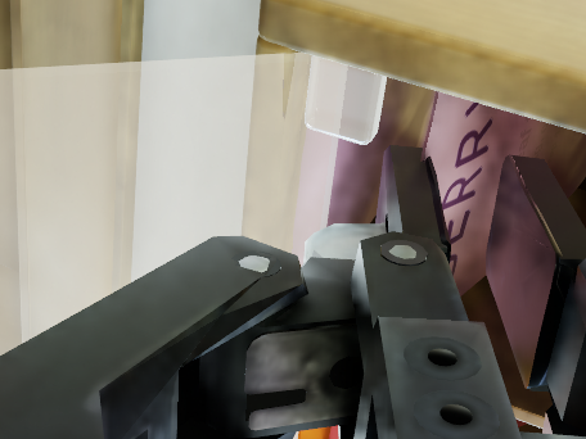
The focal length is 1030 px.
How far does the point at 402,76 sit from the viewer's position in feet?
0.461

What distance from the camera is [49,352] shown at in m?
0.101

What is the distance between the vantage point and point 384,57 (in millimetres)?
140

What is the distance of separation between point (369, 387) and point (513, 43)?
0.055 m

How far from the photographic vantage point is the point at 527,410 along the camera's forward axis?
185 millimetres

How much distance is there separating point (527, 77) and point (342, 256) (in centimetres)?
3.4

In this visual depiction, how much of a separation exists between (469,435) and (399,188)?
6.7cm

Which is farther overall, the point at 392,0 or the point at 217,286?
the point at 392,0

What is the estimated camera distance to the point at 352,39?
14.0 cm

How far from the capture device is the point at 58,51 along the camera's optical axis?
0.245m

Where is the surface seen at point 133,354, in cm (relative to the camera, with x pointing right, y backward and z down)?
(-1.6, -10.2, 1.3)

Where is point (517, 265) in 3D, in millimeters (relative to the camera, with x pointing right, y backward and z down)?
(34, -154, 7)

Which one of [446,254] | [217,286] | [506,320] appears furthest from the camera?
[506,320]

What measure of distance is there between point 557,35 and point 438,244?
33 millimetres

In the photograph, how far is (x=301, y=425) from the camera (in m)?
0.127

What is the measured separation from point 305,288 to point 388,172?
0.140ft

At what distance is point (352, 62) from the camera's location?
0.467 feet

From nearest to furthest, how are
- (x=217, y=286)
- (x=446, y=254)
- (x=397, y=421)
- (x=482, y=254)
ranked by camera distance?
(x=397, y=421) → (x=217, y=286) → (x=446, y=254) → (x=482, y=254)

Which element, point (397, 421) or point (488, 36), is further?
point (488, 36)

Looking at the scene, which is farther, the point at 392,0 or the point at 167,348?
the point at 392,0

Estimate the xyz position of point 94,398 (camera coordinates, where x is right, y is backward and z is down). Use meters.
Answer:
(-0.018, -0.095, 0.016)

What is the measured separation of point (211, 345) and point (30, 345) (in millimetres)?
20

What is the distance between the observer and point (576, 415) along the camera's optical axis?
0.437 ft
